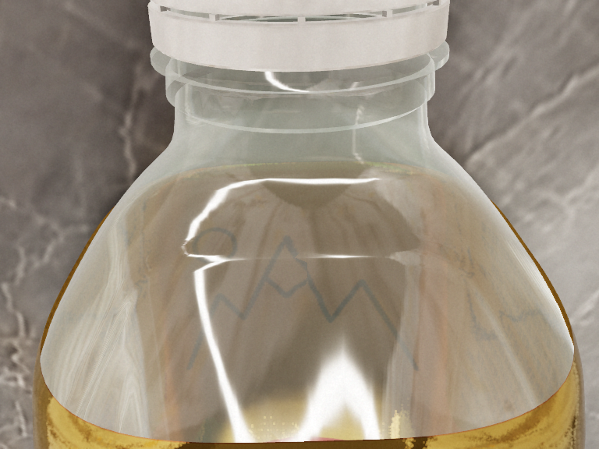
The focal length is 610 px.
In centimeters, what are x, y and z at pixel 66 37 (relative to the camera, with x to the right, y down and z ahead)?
(-3.6, -2.9, 9.5)

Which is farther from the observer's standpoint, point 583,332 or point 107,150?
point 583,332

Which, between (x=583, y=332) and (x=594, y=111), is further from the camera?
(x=583, y=332)

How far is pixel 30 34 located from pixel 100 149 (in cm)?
2.1

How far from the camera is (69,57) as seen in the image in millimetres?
96

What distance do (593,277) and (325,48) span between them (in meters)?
0.091

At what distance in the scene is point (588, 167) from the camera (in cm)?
10.7

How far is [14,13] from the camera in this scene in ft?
0.305

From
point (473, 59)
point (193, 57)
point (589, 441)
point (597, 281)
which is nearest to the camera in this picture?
point (193, 57)

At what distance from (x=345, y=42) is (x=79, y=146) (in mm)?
67

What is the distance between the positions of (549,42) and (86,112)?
0.075 meters

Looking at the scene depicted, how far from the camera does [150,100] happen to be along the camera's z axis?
3.94 inches

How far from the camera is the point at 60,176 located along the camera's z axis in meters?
0.106

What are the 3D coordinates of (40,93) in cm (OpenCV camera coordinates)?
(-4.2, -2.1, 9.9)

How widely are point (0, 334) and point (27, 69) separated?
0.056 m

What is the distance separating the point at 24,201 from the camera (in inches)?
4.28

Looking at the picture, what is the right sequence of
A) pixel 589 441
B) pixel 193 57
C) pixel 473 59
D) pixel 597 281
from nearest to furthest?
pixel 193 57 < pixel 473 59 < pixel 597 281 < pixel 589 441

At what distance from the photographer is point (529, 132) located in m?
0.104

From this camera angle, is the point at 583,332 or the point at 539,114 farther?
the point at 583,332

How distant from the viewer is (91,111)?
0.331ft

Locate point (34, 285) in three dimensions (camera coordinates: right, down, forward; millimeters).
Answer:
(-51, 12, 117)

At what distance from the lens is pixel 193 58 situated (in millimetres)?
53

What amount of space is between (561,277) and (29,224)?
10.0 centimetres
